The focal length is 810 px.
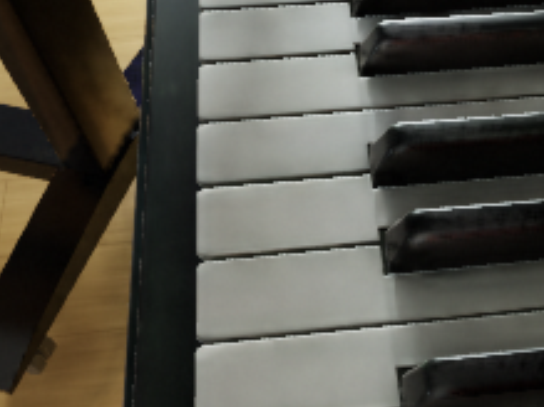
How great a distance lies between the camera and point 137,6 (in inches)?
58.08

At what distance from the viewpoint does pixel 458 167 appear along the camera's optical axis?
21.8cm

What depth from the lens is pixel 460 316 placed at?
19.5cm

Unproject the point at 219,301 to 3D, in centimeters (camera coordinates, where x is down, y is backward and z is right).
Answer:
(2.5, -20.6, -1.2)

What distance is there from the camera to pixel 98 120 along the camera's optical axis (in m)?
1.01

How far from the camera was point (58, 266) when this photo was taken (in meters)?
1.00

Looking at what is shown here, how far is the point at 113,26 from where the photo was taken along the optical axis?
4.770 feet

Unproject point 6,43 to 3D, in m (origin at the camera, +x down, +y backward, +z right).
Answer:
(-0.158, -0.901, -0.263)

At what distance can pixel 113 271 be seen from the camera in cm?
115.1

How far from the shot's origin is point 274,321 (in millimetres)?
200

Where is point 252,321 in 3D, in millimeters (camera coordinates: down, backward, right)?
(30, -201, -4)

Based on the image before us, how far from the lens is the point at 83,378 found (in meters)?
1.06
